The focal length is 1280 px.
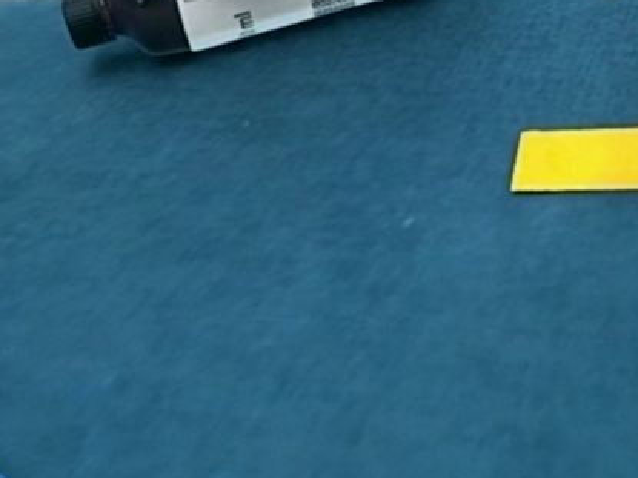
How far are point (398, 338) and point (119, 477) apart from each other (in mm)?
110

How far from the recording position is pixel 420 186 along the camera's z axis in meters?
0.540

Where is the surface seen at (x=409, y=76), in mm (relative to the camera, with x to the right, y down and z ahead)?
(44, -79, 625)

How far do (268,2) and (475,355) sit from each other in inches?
11.47

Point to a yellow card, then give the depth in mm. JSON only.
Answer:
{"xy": [540, 151], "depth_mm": 538}

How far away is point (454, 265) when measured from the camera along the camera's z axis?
1.603 ft

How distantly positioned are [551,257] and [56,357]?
0.193 m

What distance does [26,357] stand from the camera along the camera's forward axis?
0.499m

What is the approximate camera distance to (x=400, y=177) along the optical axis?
54.9 centimetres

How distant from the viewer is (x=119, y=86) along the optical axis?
0.685 meters

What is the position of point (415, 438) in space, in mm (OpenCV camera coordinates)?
(32, 65, 414)

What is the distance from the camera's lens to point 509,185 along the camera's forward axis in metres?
0.526

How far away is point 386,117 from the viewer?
23.45 inches

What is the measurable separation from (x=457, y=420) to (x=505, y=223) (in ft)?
0.369

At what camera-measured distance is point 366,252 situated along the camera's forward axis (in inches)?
20.01
